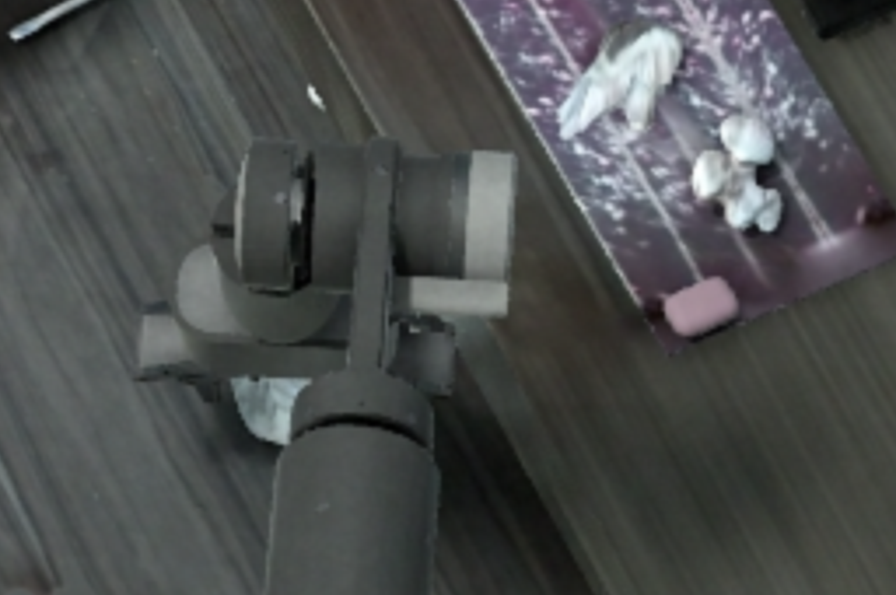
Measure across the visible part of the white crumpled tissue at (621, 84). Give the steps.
True size ≈ 3.2 cm
Opposite edges: (591, 65), (653, 104)
Size in pixels = √((653 - 591)² + (104 - 65)²) = 73 px
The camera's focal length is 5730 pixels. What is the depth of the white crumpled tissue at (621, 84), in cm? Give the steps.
Distance from the camera = focal length · true size / size in pixels = 5730 · 3.2 / 73 = 251.2 cm
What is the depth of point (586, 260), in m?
2.416
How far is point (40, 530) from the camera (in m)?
2.472
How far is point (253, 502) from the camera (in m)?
2.482
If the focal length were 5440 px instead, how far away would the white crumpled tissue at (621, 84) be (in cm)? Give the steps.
Distance from the camera = focal length · true size / size in pixels = 5440 · 3.2 / 73 = 238.5 cm
